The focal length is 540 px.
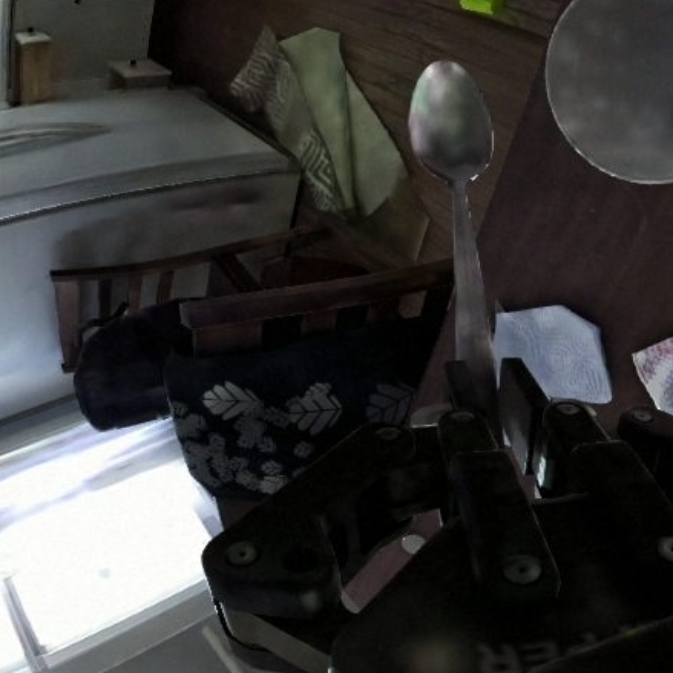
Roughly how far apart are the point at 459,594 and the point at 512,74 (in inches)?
52.88

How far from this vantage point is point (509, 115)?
1203 mm

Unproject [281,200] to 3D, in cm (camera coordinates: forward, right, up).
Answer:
(186.8, -20.0, 48.4)

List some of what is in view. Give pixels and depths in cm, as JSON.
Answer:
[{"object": "chair", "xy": [232, 278], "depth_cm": 154.9}, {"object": "green cloth", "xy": [318, 118], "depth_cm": 169.4}, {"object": "silver spoon", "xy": [442, 103], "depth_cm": 20.4}]

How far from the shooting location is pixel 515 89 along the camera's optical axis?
1.17 meters

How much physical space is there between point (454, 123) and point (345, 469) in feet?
0.51

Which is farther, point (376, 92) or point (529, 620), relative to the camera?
point (376, 92)

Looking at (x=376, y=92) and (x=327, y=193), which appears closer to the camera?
(x=376, y=92)

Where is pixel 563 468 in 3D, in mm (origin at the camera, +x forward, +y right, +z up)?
(122, 56, -33)

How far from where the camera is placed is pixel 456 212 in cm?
18.6

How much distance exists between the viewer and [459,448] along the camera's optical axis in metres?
0.11

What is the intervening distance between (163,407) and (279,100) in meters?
1.15

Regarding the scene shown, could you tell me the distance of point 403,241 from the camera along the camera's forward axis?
1.59 meters

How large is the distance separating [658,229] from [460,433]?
1.098 ft

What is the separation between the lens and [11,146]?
1.49 m

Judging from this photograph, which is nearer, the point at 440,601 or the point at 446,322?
the point at 440,601

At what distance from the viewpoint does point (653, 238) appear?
357mm

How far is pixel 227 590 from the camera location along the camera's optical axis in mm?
81
